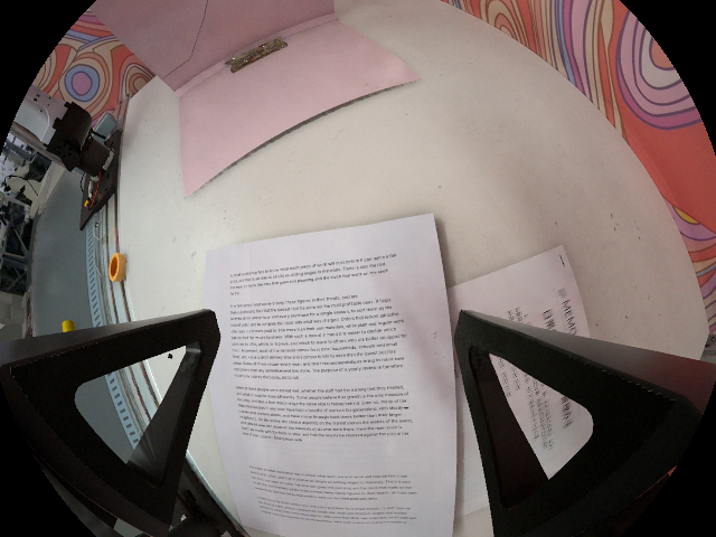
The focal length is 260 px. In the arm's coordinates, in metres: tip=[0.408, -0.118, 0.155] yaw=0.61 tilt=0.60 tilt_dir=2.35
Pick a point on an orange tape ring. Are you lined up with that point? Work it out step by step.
Orange tape ring: at (116, 275)
Going straight down, the gripper lands at: (362, 325)
Offset right in the image ≈ -0.310 m
Offset up in the image ≈ 0.041 m
Image right, in the arm's axes = (cos(yaw), sin(yaw)) = (cos(0.61), sin(0.61)) = (0.820, 0.573)
Image up, in the arm's axes = (-sin(yaw), cos(yaw)) = (-0.573, 0.820)
Move = offset right · image right + offset up · image up = -0.310 · (0.820, 0.573) + 0.041 · (-0.573, 0.820) = (-0.278, -0.144) m
Goal = tip + move = (0.408, -0.118) + (-0.278, -0.144) = (0.130, -0.262) m
Distance to move = √((-0.278)² + (-0.144)²) = 0.313 m
Lined up (within 0.02 m)? 0.313 ≥ 0.02, so no
